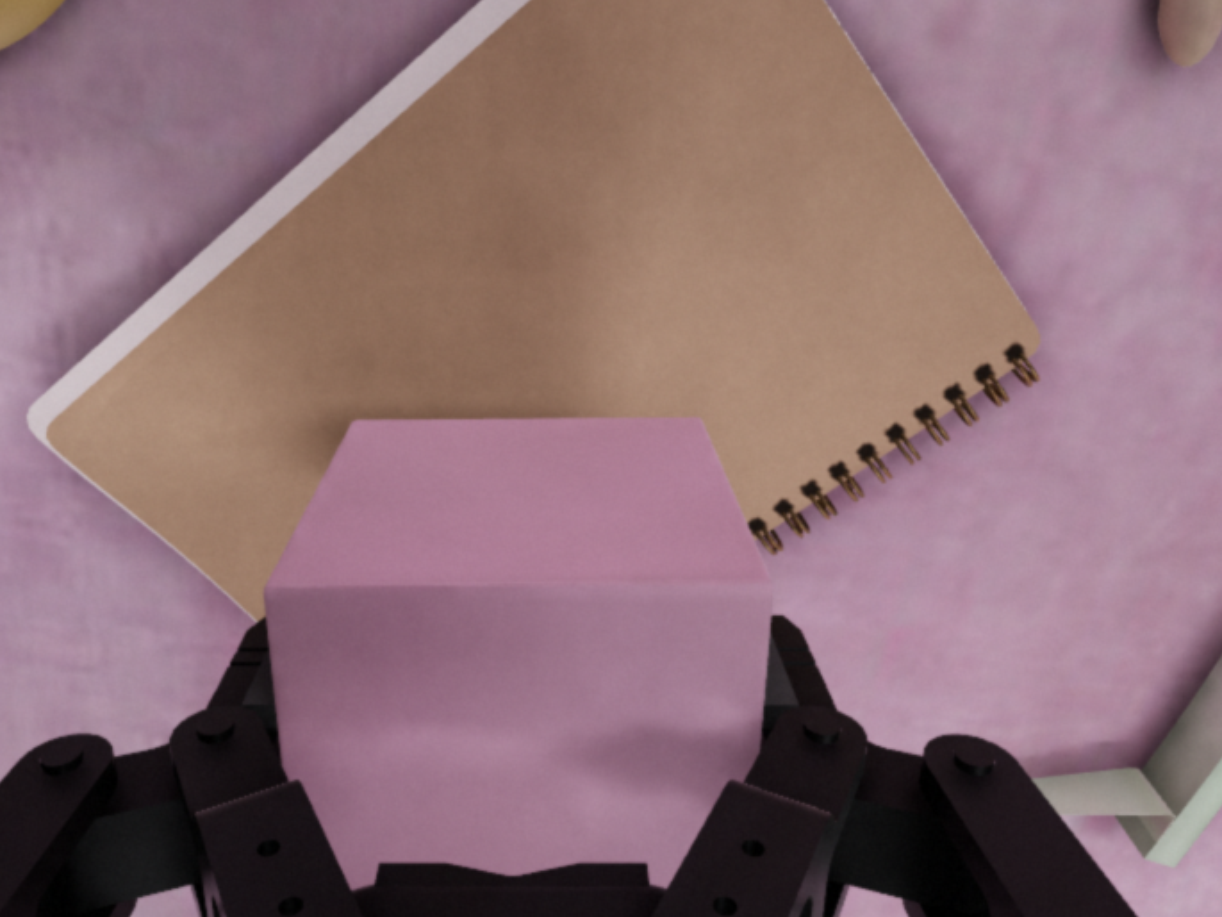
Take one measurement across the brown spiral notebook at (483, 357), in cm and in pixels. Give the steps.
True size: about 20.9 cm
Edges: (181, 556), (885, 94)
Size in the image = sqrt((885 - 181)^2 + (556 - 94)^2) = 842 px
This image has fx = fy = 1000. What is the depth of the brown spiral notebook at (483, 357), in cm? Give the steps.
Distance from the camera = focal length * true size / size in the image = 1000 * 20.9 / 842 = 24.8 cm
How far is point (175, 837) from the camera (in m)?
0.13
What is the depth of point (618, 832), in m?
0.15
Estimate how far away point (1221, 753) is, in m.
0.27
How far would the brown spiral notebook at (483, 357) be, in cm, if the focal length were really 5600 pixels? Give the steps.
Distance from the camera = focal length * true size / size in the image = 5600 * 20.9 / 842 = 139.0 cm
